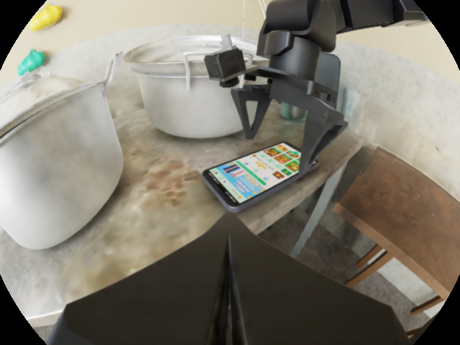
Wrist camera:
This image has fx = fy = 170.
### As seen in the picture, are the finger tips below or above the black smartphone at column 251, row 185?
below

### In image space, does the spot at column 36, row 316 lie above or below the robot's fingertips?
below

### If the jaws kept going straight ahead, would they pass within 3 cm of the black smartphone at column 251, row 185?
no

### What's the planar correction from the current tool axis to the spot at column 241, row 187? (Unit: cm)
right: 1.3 cm, down: 3.4 cm

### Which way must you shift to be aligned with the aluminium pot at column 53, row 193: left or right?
left

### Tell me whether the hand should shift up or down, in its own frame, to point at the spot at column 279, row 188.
down

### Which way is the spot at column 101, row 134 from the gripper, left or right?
left

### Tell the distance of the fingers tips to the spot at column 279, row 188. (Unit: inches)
about 5.5 in

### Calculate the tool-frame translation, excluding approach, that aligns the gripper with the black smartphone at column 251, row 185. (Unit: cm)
right: 2.6 cm, down: 3.3 cm

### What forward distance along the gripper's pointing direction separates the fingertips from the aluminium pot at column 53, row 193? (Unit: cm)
about 2.2 cm

